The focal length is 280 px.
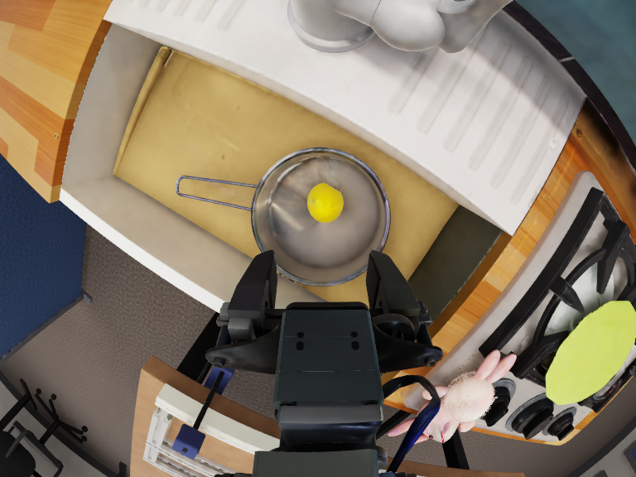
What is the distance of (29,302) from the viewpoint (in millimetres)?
541

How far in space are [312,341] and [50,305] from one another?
3.640 feet

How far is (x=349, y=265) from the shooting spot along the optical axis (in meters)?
0.24

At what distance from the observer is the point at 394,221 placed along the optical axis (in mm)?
244

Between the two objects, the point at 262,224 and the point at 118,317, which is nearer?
the point at 262,224

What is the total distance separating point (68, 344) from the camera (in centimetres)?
102.8

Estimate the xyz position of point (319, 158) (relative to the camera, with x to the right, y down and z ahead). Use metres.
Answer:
(0.001, -0.067, 0.234)

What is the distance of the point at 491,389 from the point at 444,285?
3.37 inches

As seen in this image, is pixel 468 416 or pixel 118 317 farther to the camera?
pixel 118 317

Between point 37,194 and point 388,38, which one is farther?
point 37,194

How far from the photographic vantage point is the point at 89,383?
43.94 inches

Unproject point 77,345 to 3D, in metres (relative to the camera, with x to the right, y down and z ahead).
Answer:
(-1.227, 0.547, 1.012)

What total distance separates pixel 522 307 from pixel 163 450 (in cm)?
41.0

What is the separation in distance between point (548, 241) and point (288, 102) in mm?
225

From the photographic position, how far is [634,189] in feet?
0.41

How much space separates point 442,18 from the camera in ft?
0.23

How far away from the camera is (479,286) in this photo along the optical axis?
161mm
